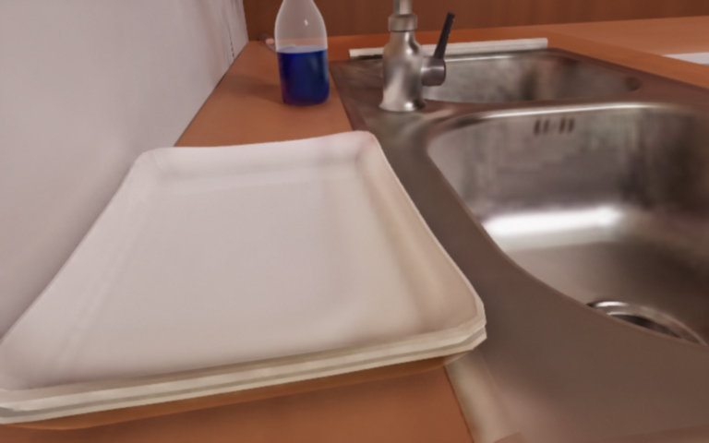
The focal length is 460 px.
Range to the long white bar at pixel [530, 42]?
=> 820 mm
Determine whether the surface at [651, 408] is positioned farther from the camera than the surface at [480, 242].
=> no
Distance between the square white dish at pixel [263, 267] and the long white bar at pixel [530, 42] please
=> 775 mm
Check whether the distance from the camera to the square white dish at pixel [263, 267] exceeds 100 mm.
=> yes
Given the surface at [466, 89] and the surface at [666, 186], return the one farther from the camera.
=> the surface at [466, 89]
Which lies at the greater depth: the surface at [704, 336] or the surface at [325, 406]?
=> the surface at [704, 336]
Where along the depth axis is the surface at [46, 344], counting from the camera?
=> 169 mm
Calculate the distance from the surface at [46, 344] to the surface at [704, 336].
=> 481 mm
